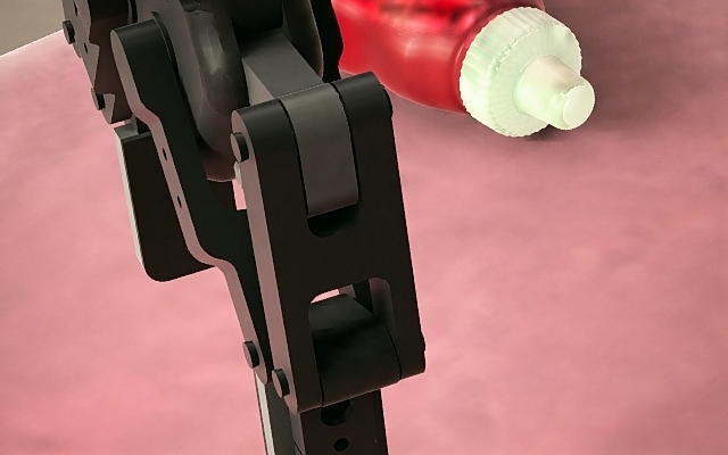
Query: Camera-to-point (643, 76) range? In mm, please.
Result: Around 874 mm.
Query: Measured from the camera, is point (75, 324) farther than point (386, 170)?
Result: Yep.
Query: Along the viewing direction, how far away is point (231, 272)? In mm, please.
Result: Around 489 mm.
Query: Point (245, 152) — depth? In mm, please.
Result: Around 446 mm.
